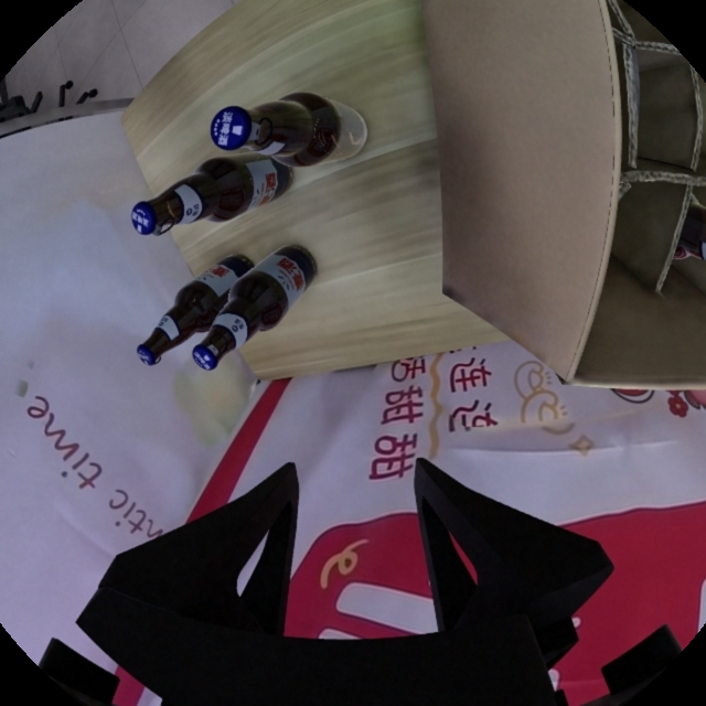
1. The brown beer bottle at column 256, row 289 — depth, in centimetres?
30.9
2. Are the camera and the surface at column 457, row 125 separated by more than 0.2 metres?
No
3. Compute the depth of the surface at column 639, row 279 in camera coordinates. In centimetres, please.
17.6
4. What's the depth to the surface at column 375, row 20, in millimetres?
195
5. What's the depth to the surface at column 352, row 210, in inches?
14.1
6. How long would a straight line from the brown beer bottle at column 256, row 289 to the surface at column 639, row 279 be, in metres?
0.373
